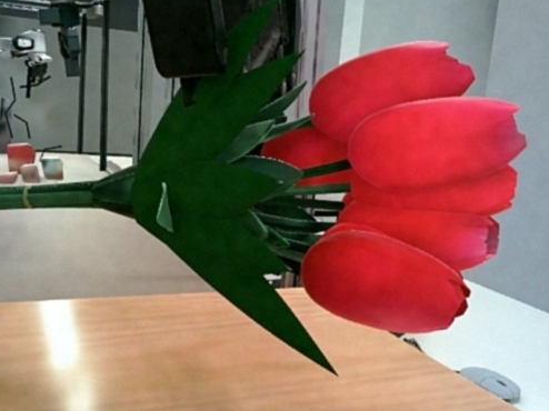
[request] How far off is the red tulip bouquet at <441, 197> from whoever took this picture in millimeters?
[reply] 244
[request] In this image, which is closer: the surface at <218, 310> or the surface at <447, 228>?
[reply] surface at <447, 228>
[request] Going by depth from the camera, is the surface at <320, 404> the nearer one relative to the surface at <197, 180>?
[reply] No
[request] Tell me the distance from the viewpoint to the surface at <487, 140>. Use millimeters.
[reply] 228
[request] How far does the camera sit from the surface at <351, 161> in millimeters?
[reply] 252
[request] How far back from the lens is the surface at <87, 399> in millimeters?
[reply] 283
